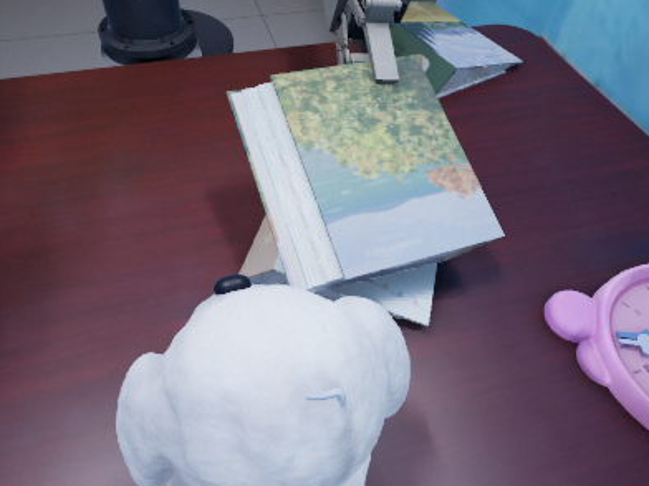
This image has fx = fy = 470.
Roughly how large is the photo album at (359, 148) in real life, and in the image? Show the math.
True span ≈ 18.4 cm
Opposite edges: (333, 66), (400, 272)
Span in the image = √((400 - 333)² + (272 - 66)²) = 217 px
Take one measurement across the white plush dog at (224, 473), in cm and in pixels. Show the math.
True span ≈ 10.7 cm
Opposite edges: (129, 468), (363, 482)
Span in the image = √((363 - 129)² + (482 - 468)²) = 234 px
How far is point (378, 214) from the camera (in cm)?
35.6
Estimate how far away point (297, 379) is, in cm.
15.7
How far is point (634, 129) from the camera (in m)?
0.56
